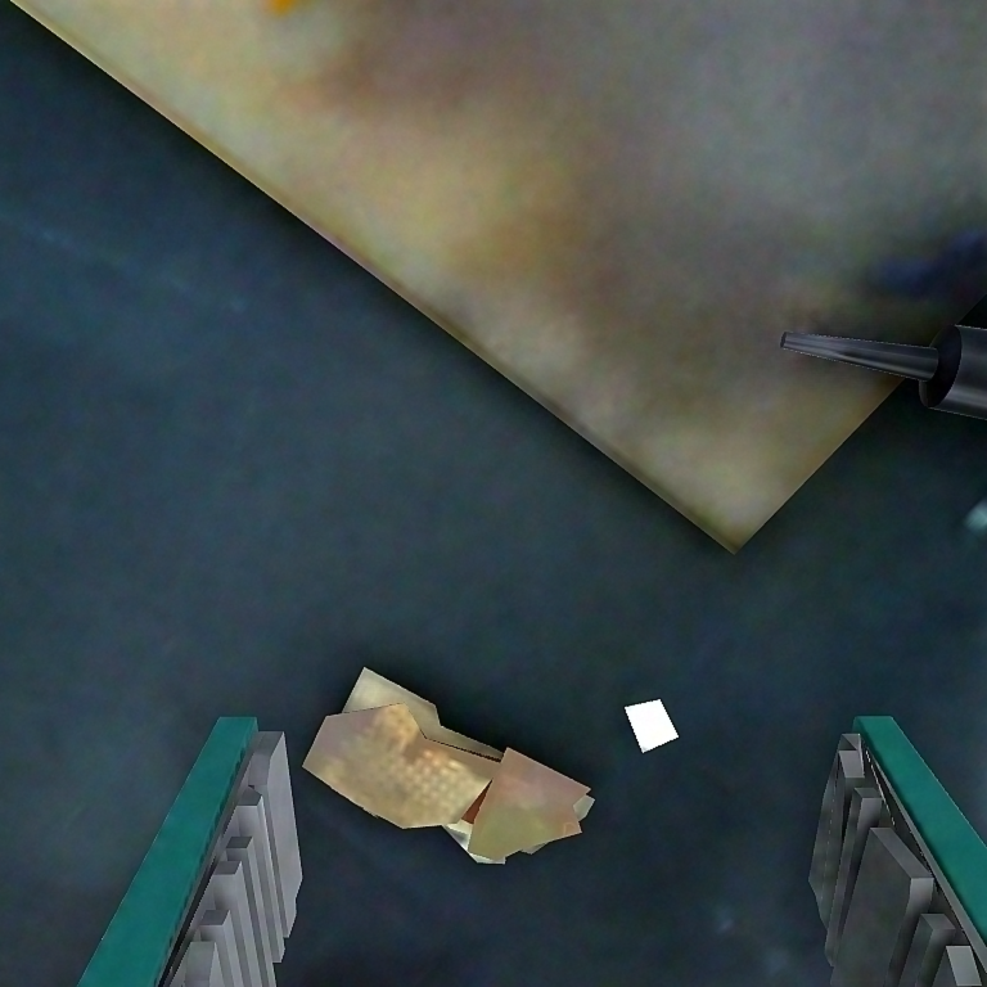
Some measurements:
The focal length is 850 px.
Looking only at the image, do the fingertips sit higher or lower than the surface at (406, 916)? higher
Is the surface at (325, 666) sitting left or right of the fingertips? left
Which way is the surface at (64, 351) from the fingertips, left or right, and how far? 7.0 centimetres left
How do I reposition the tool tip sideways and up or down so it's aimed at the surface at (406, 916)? 2.1 centimetres left and 4.7 centimetres down
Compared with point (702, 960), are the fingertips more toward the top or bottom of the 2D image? top
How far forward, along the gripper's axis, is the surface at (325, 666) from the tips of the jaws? 3.4 centimetres
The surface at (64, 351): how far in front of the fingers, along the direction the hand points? 4.8 centimetres
